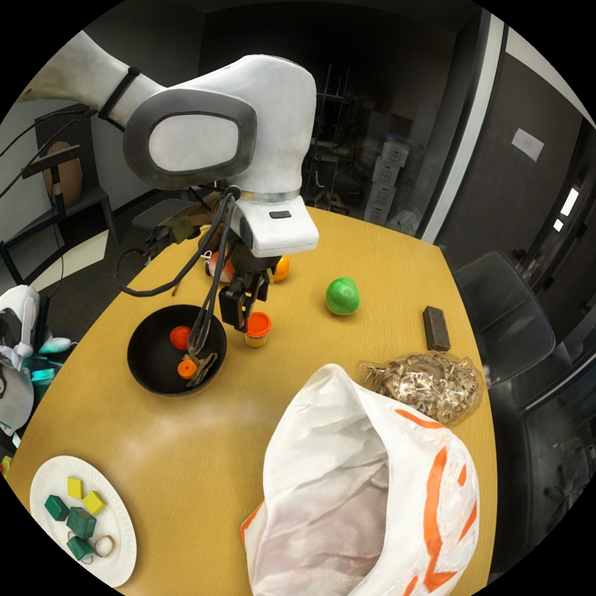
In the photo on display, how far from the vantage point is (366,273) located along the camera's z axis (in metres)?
0.651

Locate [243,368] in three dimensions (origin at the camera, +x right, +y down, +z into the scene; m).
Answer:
(-0.095, 0.124, 0.396)

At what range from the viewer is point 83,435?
23.3cm

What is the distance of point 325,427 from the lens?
0.898ft

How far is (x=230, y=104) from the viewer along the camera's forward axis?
0.129 meters

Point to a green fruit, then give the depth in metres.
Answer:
[346,295], 0.469 metres

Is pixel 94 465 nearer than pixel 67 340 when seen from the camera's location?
Yes

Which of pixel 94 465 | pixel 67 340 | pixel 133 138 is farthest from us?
pixel 67 340

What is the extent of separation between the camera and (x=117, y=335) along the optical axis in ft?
1.266

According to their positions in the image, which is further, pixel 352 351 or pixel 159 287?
pixel 352 351

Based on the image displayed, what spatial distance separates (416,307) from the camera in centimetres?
58.1

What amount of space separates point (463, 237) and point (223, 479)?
70.09 inches

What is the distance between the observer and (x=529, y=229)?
1060 mm

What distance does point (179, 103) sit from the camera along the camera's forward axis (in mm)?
111

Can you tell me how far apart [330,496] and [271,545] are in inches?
4.21

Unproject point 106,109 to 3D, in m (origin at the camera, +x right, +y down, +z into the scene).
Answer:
(-0.209, -0.207, 0.138)

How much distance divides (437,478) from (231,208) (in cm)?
30.9

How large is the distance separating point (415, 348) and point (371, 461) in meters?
0.289
